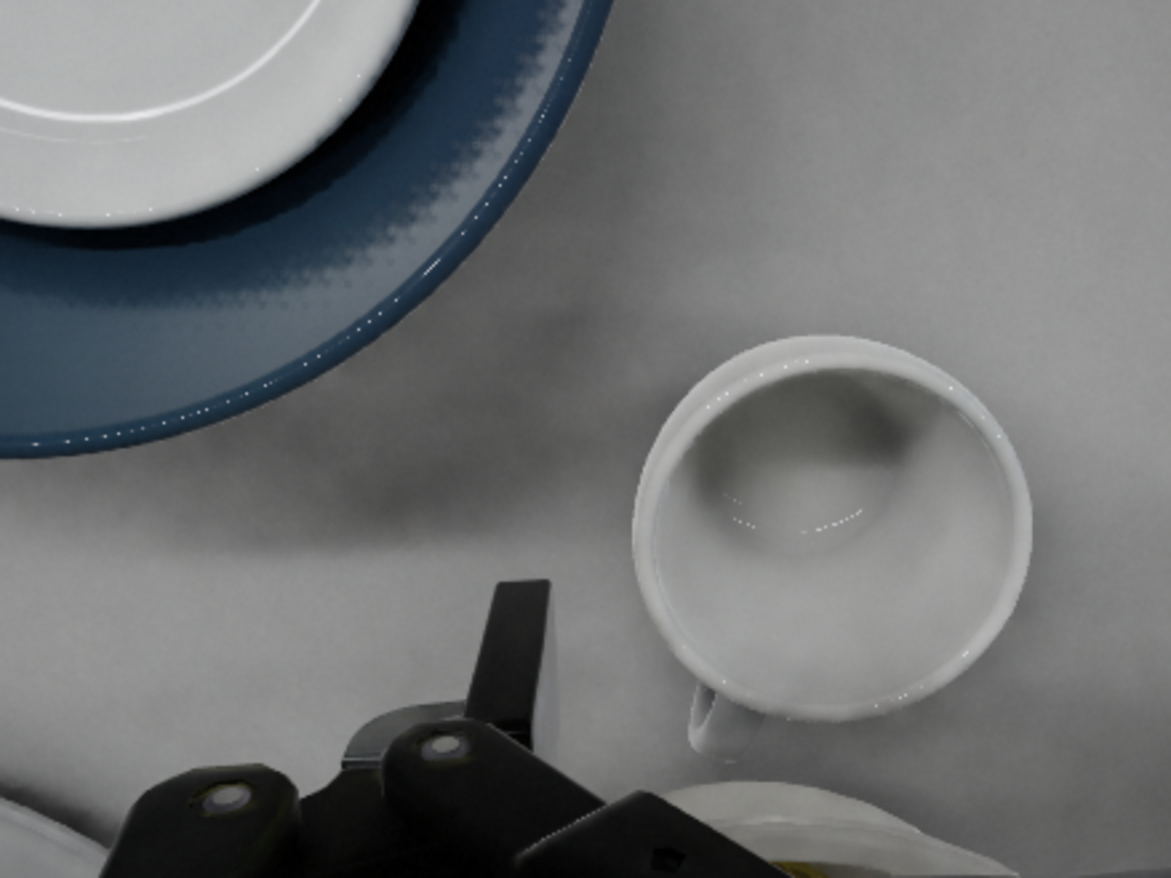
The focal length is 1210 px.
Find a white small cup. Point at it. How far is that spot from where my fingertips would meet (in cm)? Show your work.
Where the fingertips would meet: pixel (868, 593), depth ~ 17.0 cm
White small cup: pixel (809, 513), depth ~ 23.5 cm
Ahead = object depth - fingertip depth = 23.5 - 17.0 = 6.5 cm
Right of the fingertips ~ 0.0 cm
Down from the fingertips ~ -0.5 cm
Total distance = sqrt(ahead**2 + right**2 + down**2) = sqrt(6.5**2 + 0.0**2 + (-0.5)**2) = 6.5 cm
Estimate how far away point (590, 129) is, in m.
0.22
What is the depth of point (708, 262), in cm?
22.7
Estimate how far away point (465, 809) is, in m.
0.10
